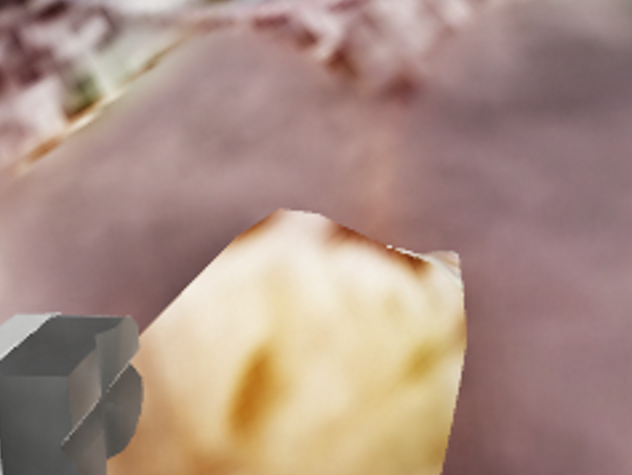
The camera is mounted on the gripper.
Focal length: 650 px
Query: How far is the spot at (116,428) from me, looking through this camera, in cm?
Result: about 9.6 cm
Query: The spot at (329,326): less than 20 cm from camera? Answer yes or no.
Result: yes
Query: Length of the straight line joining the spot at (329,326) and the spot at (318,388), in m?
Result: about 0.009 m
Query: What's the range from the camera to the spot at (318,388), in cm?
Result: about 10.4 cm
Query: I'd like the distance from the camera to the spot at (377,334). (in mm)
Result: about 107 mm
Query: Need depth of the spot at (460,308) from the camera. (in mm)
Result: about 108 mm
